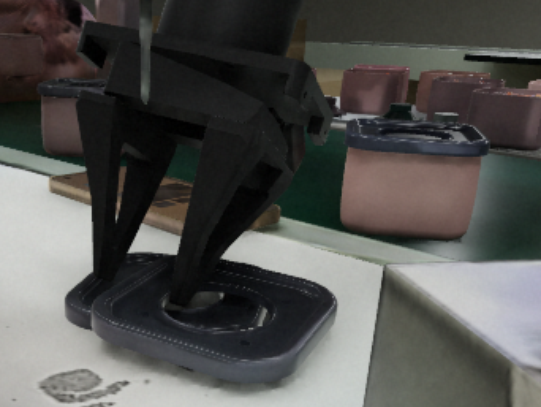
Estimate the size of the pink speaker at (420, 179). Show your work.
True size ~ 8.3 cm
Endpoints: (343, 174), (477, 183)
Apparent size = sqrt((477 - 343)**2 + (183 - 174)**2) = 134 px
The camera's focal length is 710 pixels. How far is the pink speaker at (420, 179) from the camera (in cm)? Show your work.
Depth = focal length * true size / apparent size = 710 * 8.3 / 134 = 44.0 cm
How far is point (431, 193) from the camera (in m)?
0.447
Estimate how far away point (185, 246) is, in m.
0.290
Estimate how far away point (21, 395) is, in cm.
25.3
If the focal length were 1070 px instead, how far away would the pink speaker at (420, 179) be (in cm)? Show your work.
Depth = focal length * true size / apparent size = 1070 * 8.3 / 134 = 66.3 cm
